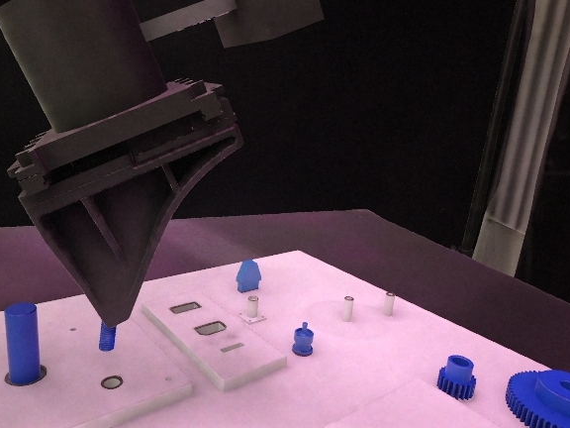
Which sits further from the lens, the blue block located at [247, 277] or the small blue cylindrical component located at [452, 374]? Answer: The blue block.
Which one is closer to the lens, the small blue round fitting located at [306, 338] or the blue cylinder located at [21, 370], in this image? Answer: The blue cylinder.
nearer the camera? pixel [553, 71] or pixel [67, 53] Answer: Pixel [67, 53].
